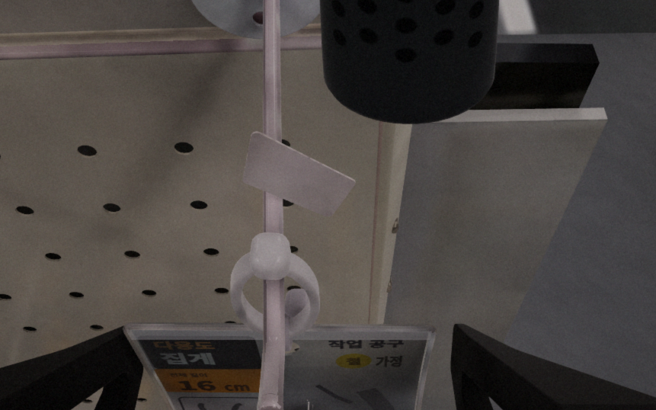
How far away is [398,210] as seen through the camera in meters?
0.26

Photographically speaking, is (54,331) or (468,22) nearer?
(468,22)

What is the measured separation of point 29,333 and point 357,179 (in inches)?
6.87

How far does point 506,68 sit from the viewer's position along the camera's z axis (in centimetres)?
25.0

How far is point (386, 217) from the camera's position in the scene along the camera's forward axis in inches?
9.74

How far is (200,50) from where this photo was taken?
183 millimetres

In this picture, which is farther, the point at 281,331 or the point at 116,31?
the point at 116,31

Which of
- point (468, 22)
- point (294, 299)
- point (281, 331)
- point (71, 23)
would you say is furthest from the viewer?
point (71, 23)

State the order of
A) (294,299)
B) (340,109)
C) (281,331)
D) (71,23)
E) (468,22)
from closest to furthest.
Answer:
1. (468,22)
2. (281,331)
3. (294,299)
4. (71,23)
5. (340,109)

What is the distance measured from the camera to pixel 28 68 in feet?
0.61

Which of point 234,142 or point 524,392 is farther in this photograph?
point 234,142

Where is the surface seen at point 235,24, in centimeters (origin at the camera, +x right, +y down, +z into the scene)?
(-2.2, -4.4, 17.2)

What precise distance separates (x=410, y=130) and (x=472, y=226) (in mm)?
91

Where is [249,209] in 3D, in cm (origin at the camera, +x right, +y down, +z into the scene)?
(-2.7, 0.2, 23.9)

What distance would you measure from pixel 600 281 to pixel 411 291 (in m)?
1.67

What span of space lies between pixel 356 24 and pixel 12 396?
0.274 feet

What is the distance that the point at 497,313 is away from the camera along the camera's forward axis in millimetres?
373

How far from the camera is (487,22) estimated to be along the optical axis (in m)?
0.09

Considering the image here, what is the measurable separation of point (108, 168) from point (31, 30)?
0.177 feet

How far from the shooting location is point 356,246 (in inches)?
10.21

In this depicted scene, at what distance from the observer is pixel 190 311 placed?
0.30 meters

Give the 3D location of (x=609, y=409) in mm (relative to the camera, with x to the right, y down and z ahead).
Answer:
(44, 32, 110)

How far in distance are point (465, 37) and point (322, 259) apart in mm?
182
